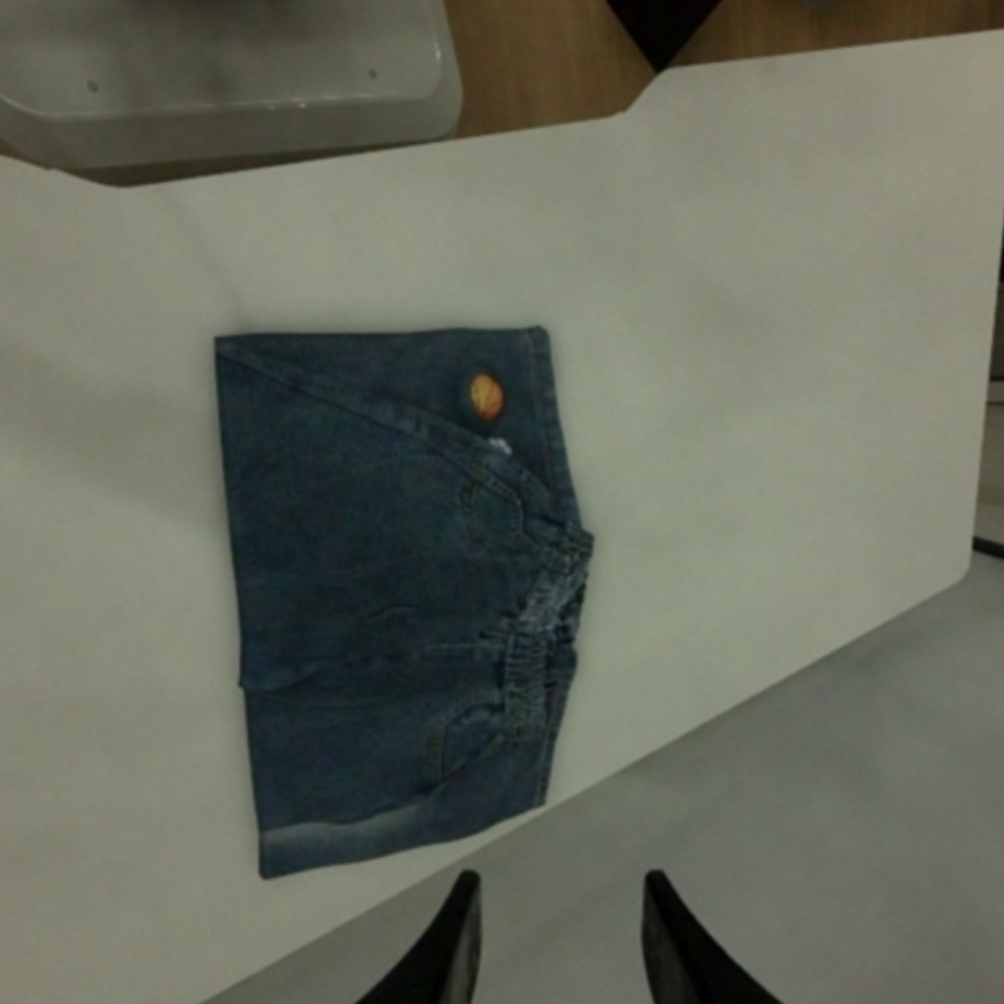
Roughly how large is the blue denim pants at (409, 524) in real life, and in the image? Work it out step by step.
Actual span ≈ 41.8 cm
Edge pixels: (395, 332), (433, 843)
Span in pixels = √((433 - 395)² + (843 - 332)²) = 512 px
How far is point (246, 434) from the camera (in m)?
0.275
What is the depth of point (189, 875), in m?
0.358
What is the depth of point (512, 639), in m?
0.360
